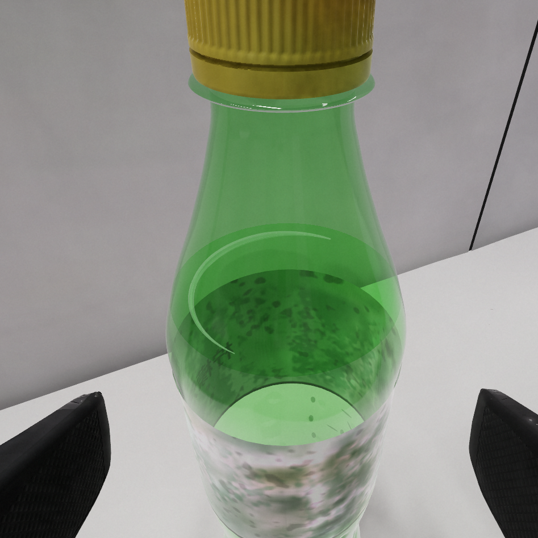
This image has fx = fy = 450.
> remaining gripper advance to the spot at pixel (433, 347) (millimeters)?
approximately 191 millimeters
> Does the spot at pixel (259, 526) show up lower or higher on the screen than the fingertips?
lower
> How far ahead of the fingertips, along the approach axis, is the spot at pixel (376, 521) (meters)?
approximately 0.079 meters
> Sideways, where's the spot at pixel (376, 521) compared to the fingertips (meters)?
0.043 meters right
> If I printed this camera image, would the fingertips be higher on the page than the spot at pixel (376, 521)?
yes
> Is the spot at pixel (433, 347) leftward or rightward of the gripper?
right
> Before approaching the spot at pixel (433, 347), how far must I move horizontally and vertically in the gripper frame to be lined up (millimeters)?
103 millimeters right and 79 millimeters down
